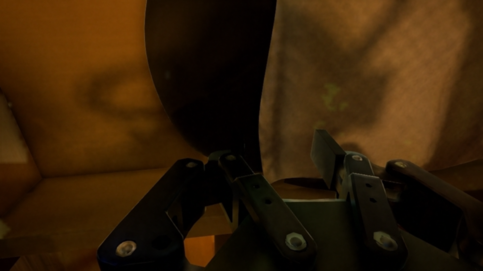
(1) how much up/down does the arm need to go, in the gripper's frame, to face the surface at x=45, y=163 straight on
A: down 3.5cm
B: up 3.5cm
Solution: A
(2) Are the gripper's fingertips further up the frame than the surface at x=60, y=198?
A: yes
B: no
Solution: A
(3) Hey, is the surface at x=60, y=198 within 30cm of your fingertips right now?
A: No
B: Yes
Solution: B
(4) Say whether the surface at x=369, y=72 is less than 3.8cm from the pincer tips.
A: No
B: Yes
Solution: A
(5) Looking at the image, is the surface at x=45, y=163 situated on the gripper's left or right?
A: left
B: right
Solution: A
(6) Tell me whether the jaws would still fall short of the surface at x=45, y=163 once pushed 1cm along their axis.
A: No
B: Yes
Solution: B
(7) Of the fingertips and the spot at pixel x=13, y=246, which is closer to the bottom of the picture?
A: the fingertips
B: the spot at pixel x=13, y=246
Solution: B
